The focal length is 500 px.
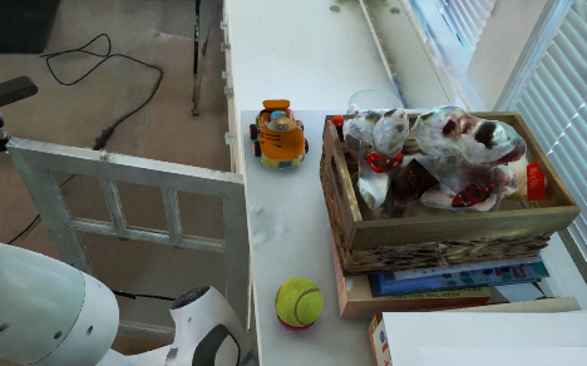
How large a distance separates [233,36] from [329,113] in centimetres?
62.9

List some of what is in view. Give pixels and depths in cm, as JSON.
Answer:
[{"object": "yellow green ball", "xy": [292, 306], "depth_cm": 62.4}, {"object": "white papers", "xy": [487, 331], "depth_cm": 57.3}, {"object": "brown woven basket", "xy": [522, 241], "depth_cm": 67.4}, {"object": "orange toy car", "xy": [284, 129], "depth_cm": 85.0}, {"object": "blue book", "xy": [417, 282], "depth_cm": 67.5}, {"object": "dark book", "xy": [517, 290], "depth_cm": 68.4}]

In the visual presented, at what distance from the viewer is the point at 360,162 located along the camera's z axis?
647mm

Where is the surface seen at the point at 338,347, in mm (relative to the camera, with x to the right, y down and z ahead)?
(61, 223, 671)

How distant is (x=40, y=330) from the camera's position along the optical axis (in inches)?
19.90

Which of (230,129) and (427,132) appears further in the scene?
(230,129)

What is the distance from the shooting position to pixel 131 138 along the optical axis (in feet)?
7.73

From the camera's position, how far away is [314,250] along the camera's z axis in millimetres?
770

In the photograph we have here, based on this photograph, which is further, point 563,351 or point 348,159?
point 348,159

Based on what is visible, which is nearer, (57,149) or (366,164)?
(366,164)

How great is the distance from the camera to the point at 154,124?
242.7 centimetres

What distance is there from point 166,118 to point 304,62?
1219 millimetres

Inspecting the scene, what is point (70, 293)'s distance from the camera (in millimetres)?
532

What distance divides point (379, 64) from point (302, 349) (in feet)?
3.31

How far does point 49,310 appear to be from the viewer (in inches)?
20.05

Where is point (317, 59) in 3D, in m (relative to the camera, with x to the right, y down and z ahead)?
(0.072, -0.361, 1.446)

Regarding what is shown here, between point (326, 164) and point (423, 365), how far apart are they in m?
0.30

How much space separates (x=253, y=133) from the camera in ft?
2.92
